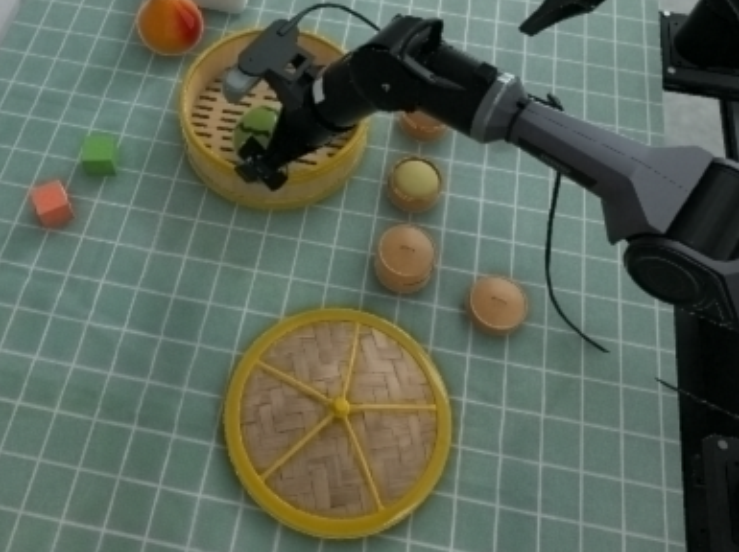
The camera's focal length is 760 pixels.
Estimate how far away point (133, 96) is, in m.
0.938
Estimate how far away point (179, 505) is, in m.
0.705
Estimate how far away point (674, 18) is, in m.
1.056
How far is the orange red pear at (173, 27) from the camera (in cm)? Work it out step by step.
Physical size ~ 7.8 cm
Edges: (147, 1), (193, 47)
Apparent size = sqrt((193 - 147)**2 + (47 - 1)**2) = 65 px
Depth = focal length * physical size / apparent size = 760 * 7.8 / 65 = 91.2 cm
